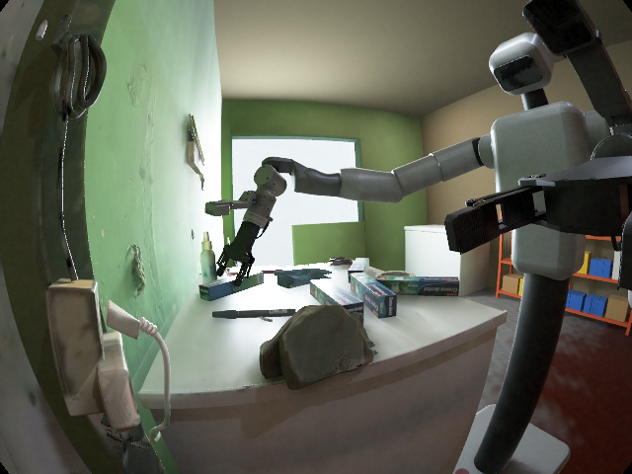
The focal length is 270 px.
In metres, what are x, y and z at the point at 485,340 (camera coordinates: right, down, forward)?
(0.289, 0.176, 0.369)

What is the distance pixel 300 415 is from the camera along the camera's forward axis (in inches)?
10.79

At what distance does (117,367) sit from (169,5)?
0.924 metres

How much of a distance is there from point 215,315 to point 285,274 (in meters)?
0.257

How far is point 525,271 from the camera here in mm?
490

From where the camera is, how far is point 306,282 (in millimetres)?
655

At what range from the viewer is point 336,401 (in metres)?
0.287

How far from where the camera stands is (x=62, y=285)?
0.121m

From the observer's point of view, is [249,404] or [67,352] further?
[249,404]

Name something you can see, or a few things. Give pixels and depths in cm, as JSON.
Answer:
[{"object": "crumpled grey-brown cloth", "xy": [302, 353], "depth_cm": 25.3}, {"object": "coiled dark cable", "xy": [97, 72], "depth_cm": 13.8}, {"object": "hanging power socket", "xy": [74, 325], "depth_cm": 11.6}, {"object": "dark grey marker", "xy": [252, 314], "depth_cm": 44.4}, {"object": "blue folded cloth", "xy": [285, 278], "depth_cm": 64.8}]

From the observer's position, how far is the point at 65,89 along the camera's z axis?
0.370 feet

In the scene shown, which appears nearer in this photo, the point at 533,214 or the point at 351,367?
the point at 533,214

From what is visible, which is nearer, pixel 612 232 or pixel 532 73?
pixel 612 232

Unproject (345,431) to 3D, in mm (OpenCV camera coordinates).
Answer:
(40, 264, 296)

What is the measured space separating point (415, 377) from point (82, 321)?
383 mm

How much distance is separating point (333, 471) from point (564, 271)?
1.903 ft

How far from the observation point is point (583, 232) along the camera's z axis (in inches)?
3.01

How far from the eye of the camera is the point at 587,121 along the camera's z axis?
0.980 ft
